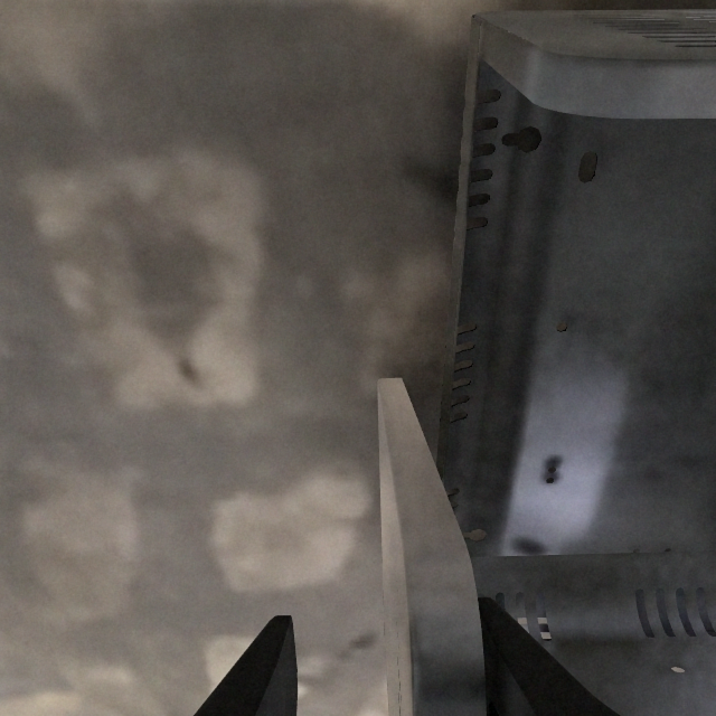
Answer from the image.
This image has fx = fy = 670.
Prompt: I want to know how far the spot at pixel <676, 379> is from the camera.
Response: 26.5 centimetres

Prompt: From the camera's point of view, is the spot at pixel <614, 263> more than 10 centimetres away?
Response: yes

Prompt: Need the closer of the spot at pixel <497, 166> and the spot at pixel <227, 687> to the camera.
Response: the spot at pixel <227, 687>

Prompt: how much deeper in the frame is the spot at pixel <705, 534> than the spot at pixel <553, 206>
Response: 8.1 centimetres

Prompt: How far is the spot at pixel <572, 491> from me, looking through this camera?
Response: 29.6 centimetres

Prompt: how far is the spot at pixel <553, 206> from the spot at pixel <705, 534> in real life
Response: 18.2 centimetres

